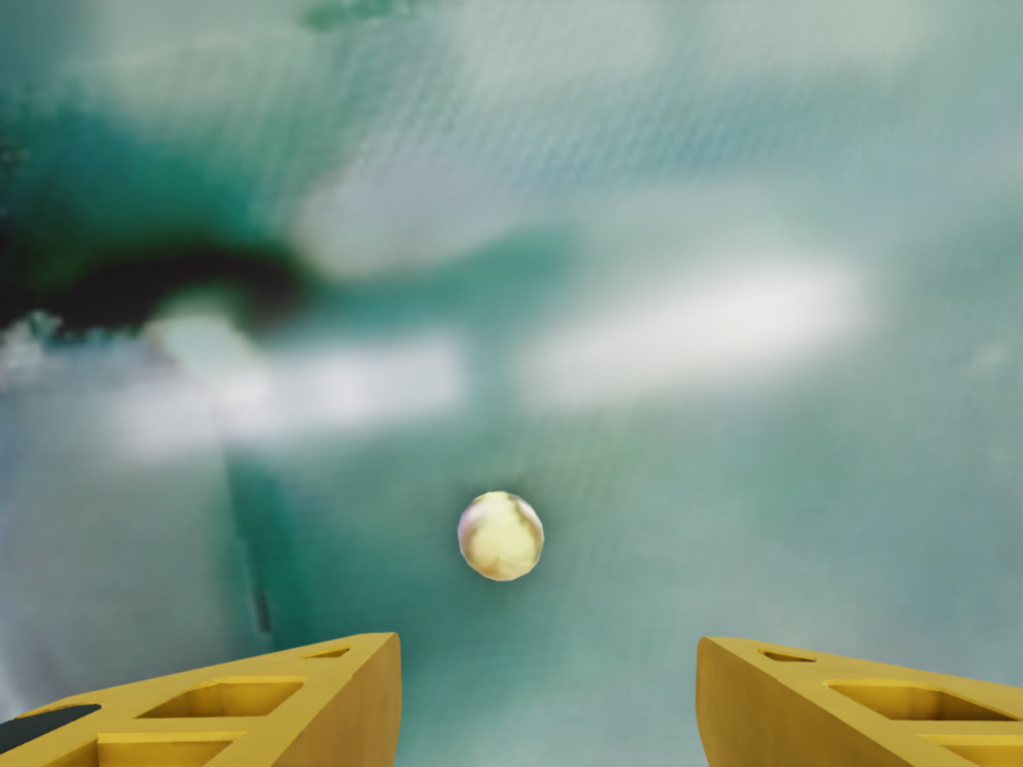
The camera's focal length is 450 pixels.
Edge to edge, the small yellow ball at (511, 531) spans 0.02 m.
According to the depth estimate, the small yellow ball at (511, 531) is 0.10 m from the camera.
